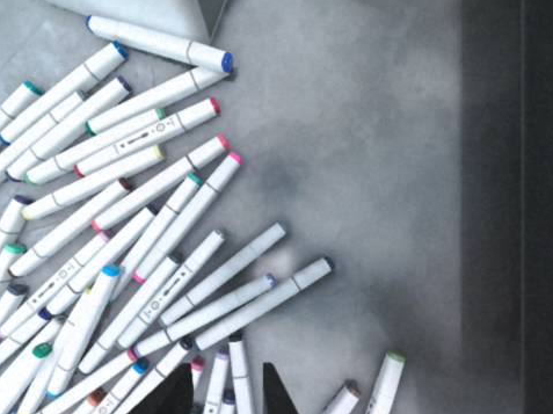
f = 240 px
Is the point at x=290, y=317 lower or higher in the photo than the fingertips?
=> higher
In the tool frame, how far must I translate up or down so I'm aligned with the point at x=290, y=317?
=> down: 2.9 in
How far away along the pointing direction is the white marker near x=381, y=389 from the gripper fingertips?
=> 4.0 in
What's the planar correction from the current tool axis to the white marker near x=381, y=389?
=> right: 4.8 in / down: 4.8 in
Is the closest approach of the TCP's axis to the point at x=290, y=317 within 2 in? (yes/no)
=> no
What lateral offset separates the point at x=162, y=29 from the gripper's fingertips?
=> left: 2.9 in
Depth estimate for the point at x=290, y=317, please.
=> 9.3 in
